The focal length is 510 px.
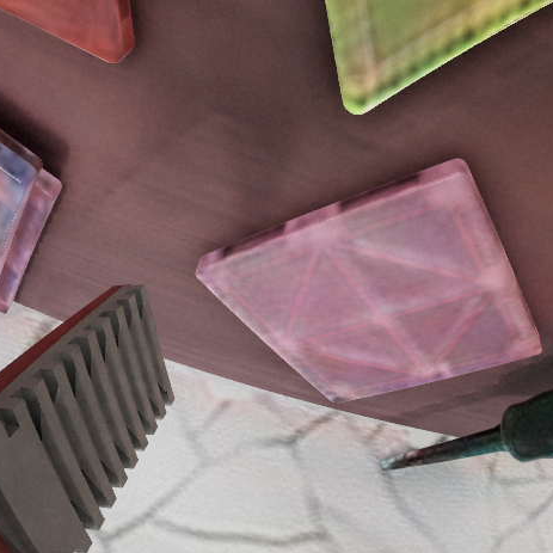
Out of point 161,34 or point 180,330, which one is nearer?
point 161,34

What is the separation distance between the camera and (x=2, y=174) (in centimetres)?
10.2

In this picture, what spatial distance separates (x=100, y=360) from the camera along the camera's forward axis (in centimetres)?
6.2

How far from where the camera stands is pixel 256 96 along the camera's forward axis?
0.100m

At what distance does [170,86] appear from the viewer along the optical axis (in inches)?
3.99

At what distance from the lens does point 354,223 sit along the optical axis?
112 millimetres

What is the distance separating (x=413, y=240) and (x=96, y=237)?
88 millimetres

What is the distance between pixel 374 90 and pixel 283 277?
56 millimetres

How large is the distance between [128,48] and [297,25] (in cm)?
3.4

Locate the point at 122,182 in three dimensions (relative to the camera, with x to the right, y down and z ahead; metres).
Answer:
(-0.040, -0.023, 0.123)

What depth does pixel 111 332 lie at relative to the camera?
65 millimetres

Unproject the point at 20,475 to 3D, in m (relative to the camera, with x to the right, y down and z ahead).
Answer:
(-0.026, 0.019, 0.044)

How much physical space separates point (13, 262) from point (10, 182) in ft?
0.166

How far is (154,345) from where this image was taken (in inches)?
3.04

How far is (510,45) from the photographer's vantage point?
0.080 m

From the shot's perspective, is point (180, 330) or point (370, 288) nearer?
point (370, 288)

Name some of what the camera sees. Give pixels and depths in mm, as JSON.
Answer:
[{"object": "pink square tile", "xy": [412, 243], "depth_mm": 113}]
